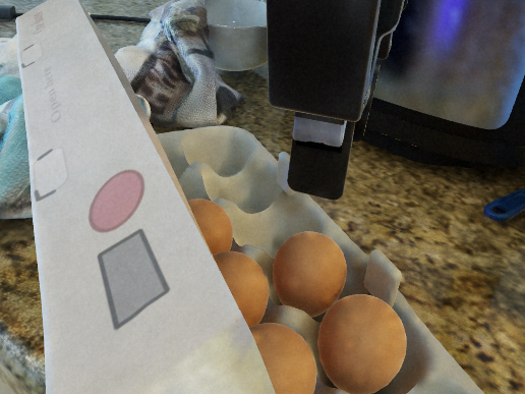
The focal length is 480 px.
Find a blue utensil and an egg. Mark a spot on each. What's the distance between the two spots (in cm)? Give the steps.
Blue utensil: at (517, 202), depth ≈ 35.5 cm
Egg: at (310, 281), depth ≈ 22.1 cm
Difference in the image plane ≈ 16.8 cm
Depth difference = 35.5 - 22.1 = 13.4 cm
Straight-line distance = sqrt(difference in the image plane^2 + depth difference^2) = sqrt(16.8^2 + 13.4^2) = 21.5 cm
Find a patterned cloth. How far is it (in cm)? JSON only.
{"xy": [178, 16], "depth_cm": 47.2}
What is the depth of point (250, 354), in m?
0.072
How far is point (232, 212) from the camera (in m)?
0.285
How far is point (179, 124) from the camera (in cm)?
43.0
